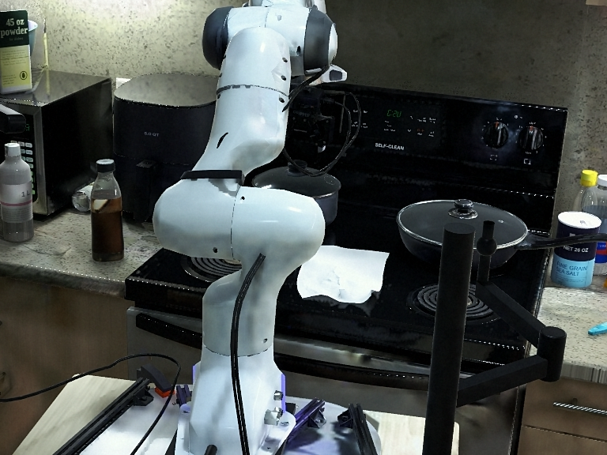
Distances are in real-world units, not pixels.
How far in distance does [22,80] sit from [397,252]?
0.956 m

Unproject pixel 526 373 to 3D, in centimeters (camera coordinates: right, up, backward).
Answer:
(28.0, -18.3, -126.3)

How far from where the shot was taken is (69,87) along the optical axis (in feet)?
7.878

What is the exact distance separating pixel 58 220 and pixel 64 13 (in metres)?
0.566

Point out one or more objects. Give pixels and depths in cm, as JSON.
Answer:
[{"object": "dark frying pan", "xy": [500, 255], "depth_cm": 198.9}, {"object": "paper towel", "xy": [330, 268], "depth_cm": 200.1}, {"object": "bottle", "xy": [105, 185], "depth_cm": 208.6}]

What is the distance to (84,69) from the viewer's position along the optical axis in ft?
8.510

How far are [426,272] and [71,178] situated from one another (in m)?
0.902

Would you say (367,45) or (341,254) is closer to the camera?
(341,254)

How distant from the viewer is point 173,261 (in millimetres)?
2030

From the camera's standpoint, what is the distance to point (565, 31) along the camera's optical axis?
7.232ft

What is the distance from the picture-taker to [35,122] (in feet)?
7.344

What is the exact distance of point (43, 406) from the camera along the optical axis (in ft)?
7.411

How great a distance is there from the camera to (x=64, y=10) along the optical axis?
2.555 meters

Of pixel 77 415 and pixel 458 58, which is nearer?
pixel 77 415

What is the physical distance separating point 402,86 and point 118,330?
859 mm

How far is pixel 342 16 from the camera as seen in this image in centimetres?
234.2

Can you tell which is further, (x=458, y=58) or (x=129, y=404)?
(x=458, y=58)

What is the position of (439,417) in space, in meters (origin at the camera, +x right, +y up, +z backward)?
(0.160, -0.225, -1.192)
